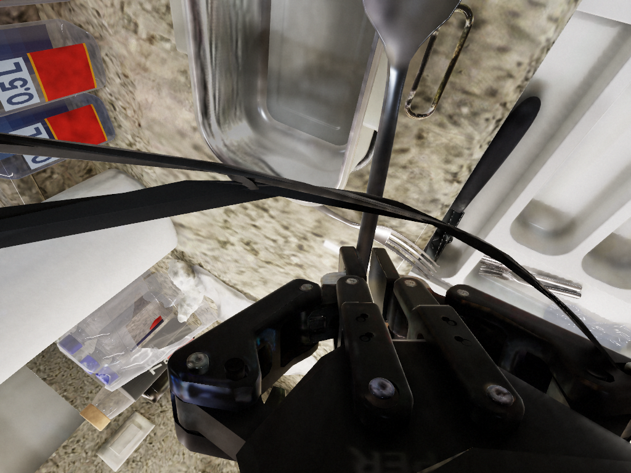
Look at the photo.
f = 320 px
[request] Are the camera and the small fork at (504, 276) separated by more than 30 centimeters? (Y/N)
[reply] Y
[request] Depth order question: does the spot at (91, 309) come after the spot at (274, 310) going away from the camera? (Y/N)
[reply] Y
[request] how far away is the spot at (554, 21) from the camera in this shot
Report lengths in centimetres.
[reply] 16.8 centimeters
